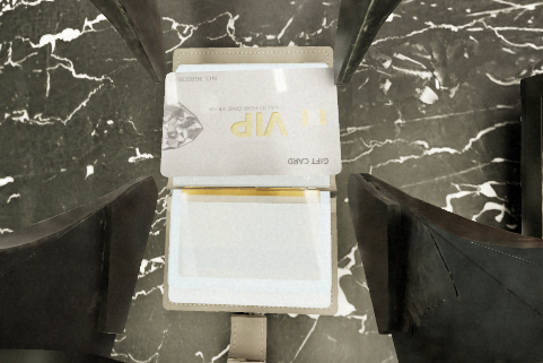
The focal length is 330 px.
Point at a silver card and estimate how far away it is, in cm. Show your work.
Position in the image: (257, 131)
Endpoints: (163, 123), (338, 120)
Size in pixels = sqrt((338 - 163)^2 + (123 - 120)^2) = 175 px
True size ≈ 8.5 cm
Distance = focal length * true size / size in pixels = 330 * 8.5 / 175 = 16.0 cm
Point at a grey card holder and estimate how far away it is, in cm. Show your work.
Position in the image: (207, 271)
Endpoints: (165, 245), (337, 245)
Size in pixels = 337 - 165 = 172 px
True size ≈ 10.4 cm
Distance = focal length * true size / size in pixels = 330 * 10.4 / 172 = 20.0 cm
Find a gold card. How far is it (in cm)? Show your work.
Position in the image: (245, 192)
Endpoints: (180, 192), (320, 192)
Size in pixels = 320 - 180 = 140 px
True size ≈ 8.6 cm
Distance = focal length * true size / size in pixels = 330 * 8.6 / 140 = 20.3 cm
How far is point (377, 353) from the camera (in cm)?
19.0
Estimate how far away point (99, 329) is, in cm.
11.0
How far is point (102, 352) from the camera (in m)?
0.112
